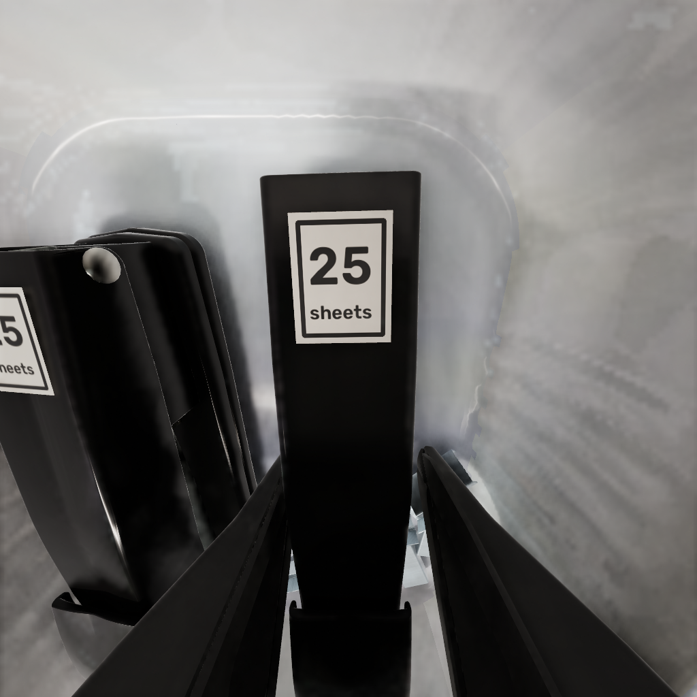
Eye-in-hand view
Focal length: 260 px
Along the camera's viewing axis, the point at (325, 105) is 6.2 cm out.
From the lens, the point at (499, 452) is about 9.0 cm away.
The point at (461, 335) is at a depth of 8.6 cm.
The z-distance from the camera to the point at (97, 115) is 6.2 cm.
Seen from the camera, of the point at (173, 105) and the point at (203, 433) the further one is the point at (203, 433).
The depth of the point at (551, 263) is 6.6 cm.
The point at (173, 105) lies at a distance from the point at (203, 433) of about 8.8 cm.
